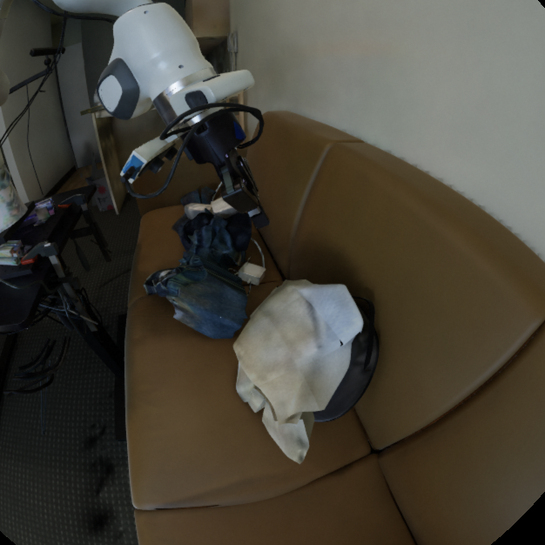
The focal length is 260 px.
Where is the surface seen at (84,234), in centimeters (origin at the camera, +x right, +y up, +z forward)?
(-54.9, 10.1, 62.0)

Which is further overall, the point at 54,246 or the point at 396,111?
the point at 396,111

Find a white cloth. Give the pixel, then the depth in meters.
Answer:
(279, 363), 0.365 meters

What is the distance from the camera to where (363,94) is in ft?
1.901

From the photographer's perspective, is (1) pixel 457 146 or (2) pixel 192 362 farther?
(2) pixel 192 362

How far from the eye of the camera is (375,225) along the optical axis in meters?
0.452

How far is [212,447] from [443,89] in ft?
2.727

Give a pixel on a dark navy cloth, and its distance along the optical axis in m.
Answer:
[240, 232], 0.766 m

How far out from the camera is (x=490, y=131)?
299 millimetres

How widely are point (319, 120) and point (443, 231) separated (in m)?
0.709

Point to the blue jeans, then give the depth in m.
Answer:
(206, 273), 0.609 m

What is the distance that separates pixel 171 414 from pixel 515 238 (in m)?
0.706

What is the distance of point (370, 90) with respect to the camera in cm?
54.8

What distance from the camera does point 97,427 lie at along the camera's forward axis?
74.9cm

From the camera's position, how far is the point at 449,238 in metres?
0.327

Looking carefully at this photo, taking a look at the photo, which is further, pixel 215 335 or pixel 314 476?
pixel 215 335

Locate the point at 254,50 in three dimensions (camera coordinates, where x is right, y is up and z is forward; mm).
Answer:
(-84, 1374, 1199)

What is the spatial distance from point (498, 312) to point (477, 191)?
0.255 meters

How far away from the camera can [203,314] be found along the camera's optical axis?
56.7cm

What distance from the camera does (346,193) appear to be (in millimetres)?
523
